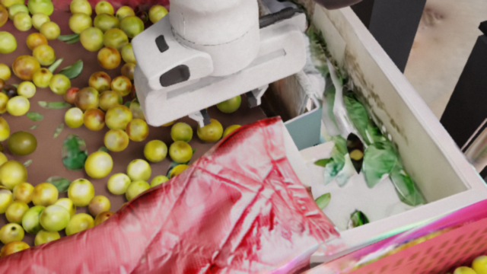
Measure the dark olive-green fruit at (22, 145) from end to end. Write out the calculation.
Real size ≈ 3.7 cm
Endpoints: (22, 130), (22, 156)
Apparent size = 156 - 130 = 26 px
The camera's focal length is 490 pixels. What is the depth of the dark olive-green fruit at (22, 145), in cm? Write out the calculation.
Distance from the camera = focal length * real size / apparent size = 490 * 3.7 / 26 = 69.7 cm
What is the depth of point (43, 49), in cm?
82.3
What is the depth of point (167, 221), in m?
0.585
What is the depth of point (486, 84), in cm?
78.1
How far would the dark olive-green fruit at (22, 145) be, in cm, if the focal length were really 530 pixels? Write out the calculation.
Distance from the camera = focal length * real size / apparent size = 530 * 3.7 / 26 = 75.4 cm
